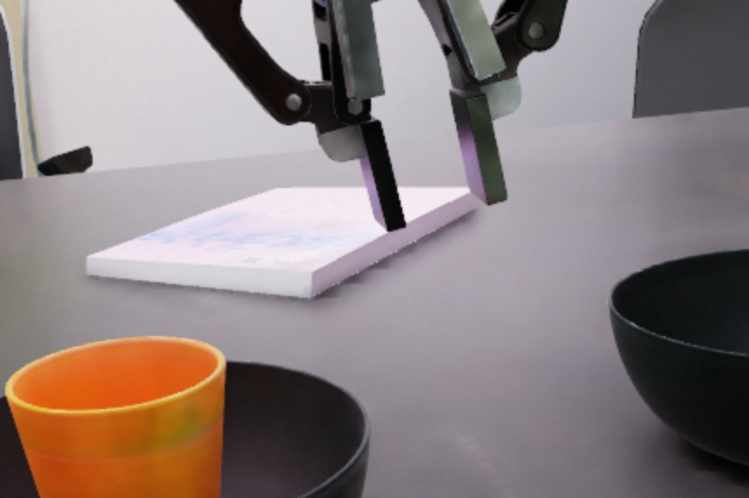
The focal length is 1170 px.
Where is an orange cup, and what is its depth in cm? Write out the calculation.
Location: (122, 434)
Endpoints: (26, 456), (222, 428)
Span in the image = sqrt((222 - 26)**2 + (456 - 428)**2) = 198 px
Physical span ~ 6.9 cm
Distance from the camera = focal length * physical span / span in the image = 1170 * 6.9 / 198 = 40.8 cm
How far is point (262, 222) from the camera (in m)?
0.98
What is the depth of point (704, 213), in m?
0.92
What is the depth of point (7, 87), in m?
1.97
